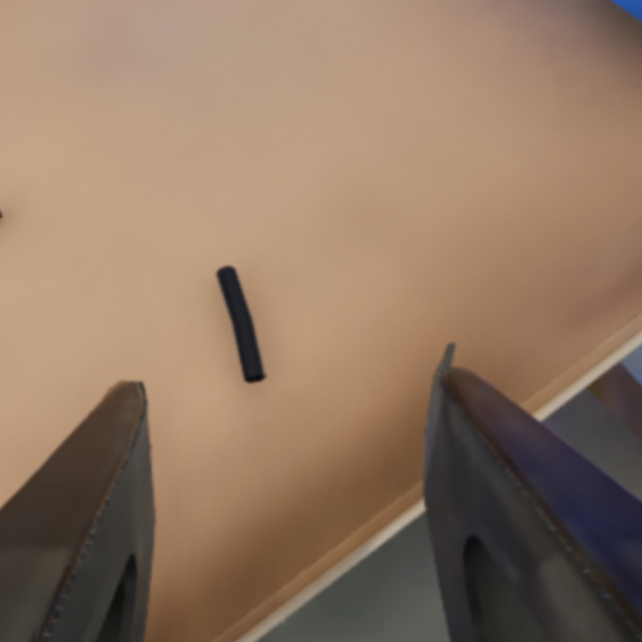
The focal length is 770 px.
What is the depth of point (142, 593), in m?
0.080
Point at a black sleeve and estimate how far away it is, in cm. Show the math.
Location: (236, 314)
Edge pixels: (226, 266), (256, 381)
Size in pixels = √((256 − 226)² + (381 − 266)²) = 119 px
Actual size ≈ 1.8 cm
Distance = focal length × actual size ÷ size in pixels = 770 × 1.8 ÷ 119 = 11.6 cm
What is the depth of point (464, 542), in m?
0.075
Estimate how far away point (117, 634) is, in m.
0.076
